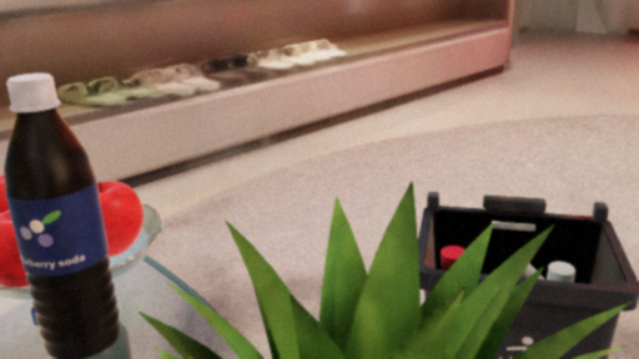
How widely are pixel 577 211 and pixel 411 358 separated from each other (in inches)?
65.36

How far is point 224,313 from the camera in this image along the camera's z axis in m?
1.23

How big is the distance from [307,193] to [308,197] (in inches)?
1.13

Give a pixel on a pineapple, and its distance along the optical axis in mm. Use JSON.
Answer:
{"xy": [456, 325], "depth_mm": 120}

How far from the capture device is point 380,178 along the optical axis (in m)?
1.89

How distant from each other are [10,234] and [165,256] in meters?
0.94

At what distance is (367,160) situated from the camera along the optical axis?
80.99 inches

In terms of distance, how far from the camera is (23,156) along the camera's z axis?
0.43 metres

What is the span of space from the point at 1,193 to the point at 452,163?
155.0 centimetres

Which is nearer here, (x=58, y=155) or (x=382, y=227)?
(x=58, y=155)

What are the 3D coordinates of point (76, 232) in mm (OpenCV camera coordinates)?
(-176, 38, 450)

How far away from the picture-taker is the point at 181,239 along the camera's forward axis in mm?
1549

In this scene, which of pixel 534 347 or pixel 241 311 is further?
pixel 241 311

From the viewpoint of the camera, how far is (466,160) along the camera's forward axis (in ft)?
6.63

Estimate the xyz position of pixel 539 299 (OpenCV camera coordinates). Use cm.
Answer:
(24.1, 13.2, 67.8)

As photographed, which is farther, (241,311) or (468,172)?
(468,172)

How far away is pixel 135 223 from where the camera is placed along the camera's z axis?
62.4cm

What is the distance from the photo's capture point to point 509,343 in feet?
2.38
